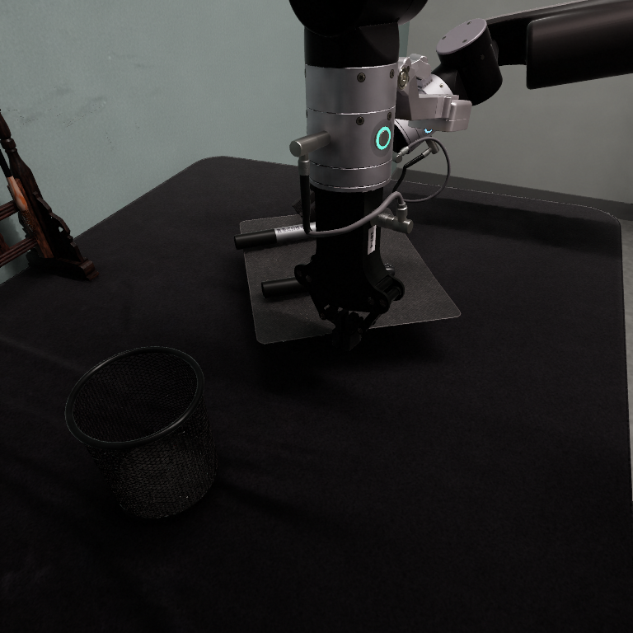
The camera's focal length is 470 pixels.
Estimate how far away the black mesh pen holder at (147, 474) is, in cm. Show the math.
Actual span ≈ 12.8 cm
Edges: (108, 357), (201, 501)
Apparent span = √((201 - 108)² + (501 - 357)²) = 171 px
Distance from the camera = focal length × actual span / apparent span = 470 × 12.8 / 171 = 35.2 cm
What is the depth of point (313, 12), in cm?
25.6
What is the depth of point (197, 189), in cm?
80.0
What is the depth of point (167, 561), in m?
0.321
